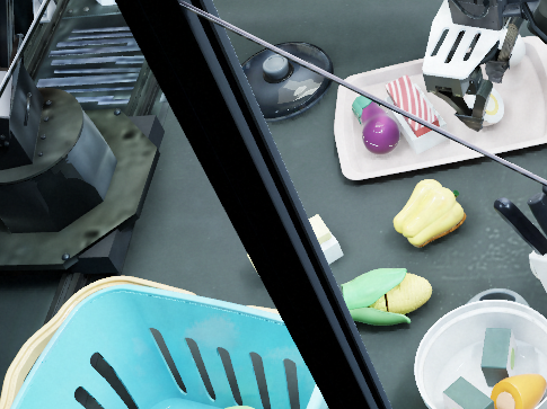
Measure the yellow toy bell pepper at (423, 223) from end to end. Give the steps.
Real size: about 5.8 cm
Opposite edges: (411, 243), (447, 189)
Size in pixels = sqrt((447 - 411)^2 + (243 - 189)^2) = 65 px
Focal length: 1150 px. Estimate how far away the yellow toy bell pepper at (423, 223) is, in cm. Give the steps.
Depth = focal length * real size / size in pixels = 1150 * 5.8 / 65 = 102.6 cm
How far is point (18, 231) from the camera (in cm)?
112.9
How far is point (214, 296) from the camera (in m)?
1.081
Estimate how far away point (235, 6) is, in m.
1.345
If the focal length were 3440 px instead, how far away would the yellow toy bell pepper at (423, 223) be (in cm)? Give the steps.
Depth = focal length * real size / size in pixels = 3440 * 5.8 / 65 = 307.0 cm
